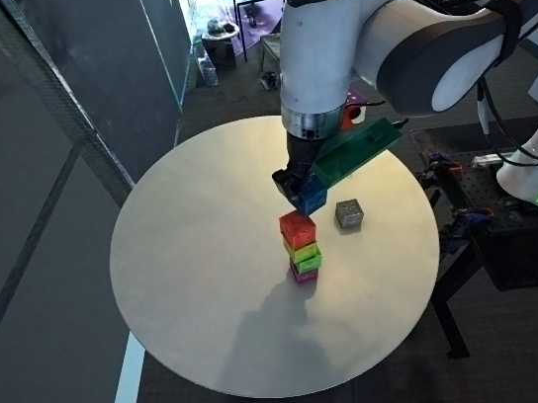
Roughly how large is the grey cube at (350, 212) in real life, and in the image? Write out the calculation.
Real size ≈ 7.1 cm
Opposite edges: (336, 216), (362, 210)
Apparent size = √((362 − 336)² + (216 − 210)²) = 27 px
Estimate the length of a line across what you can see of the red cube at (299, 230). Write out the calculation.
Real size ≈ 7.6 cm
Opposite edges: (290, 212), (306, 244)
Apparent size = √((306 − 290)² + (244 − 212)²) = 36 px
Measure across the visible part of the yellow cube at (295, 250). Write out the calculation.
Real size ≈ 6.5 cm
Opposite edges: (285, 249), (315, 253)
Apparent size = √((315 − 285)² + (253 − 249)²) = 30 px
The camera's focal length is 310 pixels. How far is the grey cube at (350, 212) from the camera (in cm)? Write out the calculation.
Depth = focal length × real size / apparent size = 310 × 7.1 / 27 = 81.5 cm
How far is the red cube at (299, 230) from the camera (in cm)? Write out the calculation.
Depth = focal length × real size / apparent size = 310 × 7.6 / 36 = 65.4 cm
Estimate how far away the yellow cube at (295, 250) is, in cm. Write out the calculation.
Depth = focal length × real size / apparent size = 310 × 6.5 / 30 = 67.2 cm
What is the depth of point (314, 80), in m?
0.342
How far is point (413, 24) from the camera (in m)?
0.304
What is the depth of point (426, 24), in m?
0.297
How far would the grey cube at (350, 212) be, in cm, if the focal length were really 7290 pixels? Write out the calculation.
Depth = focal length × real size / apparent size = 7290 × 7.1 / 27 = 1917.0 cm
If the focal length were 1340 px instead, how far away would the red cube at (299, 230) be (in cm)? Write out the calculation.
Depth = focal length × real size / apparent size = 1340 × 7.6 / 36 = 282.9 cm
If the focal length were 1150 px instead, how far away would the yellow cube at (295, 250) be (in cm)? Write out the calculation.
Depth = focal length × real size / apparent size = 1150 × 6.5 / 30 = 249.2 cm
